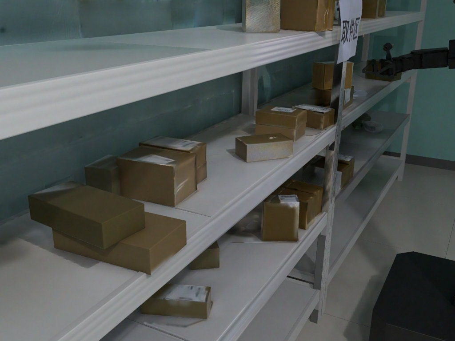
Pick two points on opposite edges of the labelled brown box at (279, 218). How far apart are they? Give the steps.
Physical span ≈ 16.4 cm
Endpoints: (279, 241), (281, 194)
Span in the image = √((281 − 279)² + (241 − 194)²) = 47 px
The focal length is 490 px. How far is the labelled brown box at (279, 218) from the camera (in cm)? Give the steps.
Distance = focal length × physical span ÷ span in the image = 490 × 16.4 ÷ 47 = 171.0 cm
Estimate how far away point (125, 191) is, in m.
1.174
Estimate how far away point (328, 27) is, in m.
1.467
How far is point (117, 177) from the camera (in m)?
1.160
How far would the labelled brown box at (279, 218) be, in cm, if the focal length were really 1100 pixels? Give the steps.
Distance = focal length × physical span ÷ span in the image = 1100 × 16.4 ÷ 47 = 383.8 cm
